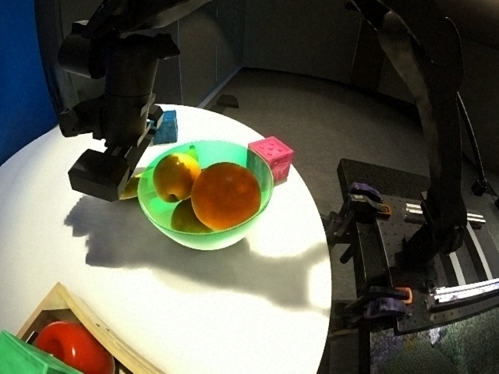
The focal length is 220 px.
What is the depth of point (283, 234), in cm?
28.0
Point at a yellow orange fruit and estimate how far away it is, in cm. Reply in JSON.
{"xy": [169, 182], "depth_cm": 21.8}
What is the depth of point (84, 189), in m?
0.175
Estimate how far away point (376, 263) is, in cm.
32.3
